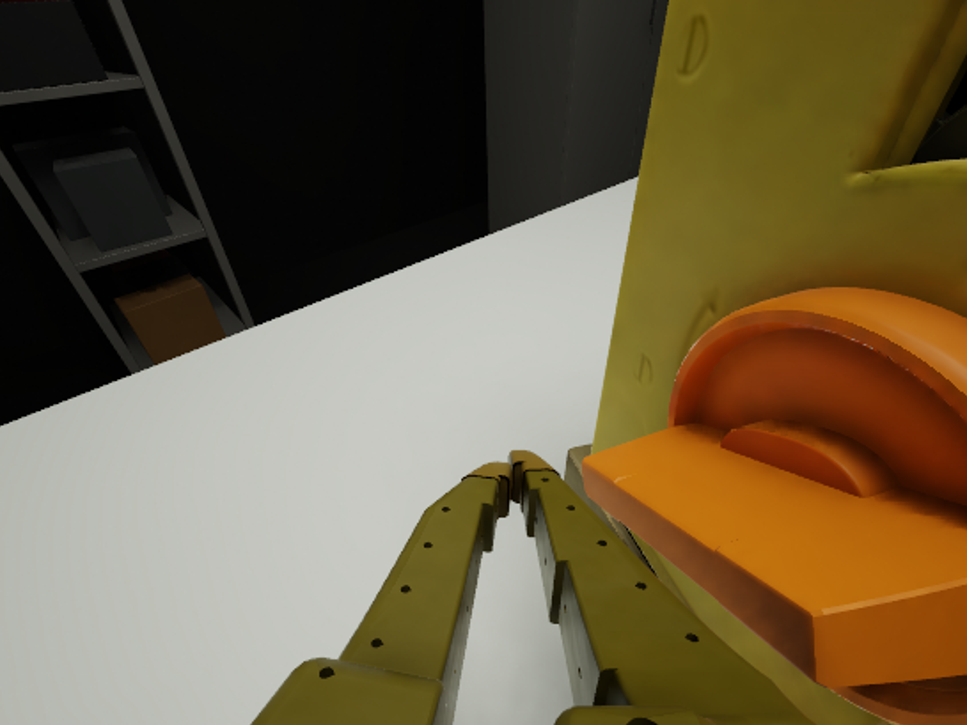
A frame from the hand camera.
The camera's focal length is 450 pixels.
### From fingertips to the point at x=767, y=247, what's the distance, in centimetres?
9.1 centimetres

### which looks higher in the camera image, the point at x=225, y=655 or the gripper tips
the gripper tips

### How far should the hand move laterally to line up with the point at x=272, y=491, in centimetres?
left: 13.8 centimetres

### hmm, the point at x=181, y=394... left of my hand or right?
left

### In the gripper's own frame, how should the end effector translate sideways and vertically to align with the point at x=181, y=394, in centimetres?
left: 26.7 centimetres, then down: 14.5 centimetres

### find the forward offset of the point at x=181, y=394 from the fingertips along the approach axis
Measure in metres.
0.287 metres

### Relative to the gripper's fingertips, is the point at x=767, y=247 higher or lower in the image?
higher

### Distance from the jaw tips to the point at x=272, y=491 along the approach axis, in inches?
6.5 inches

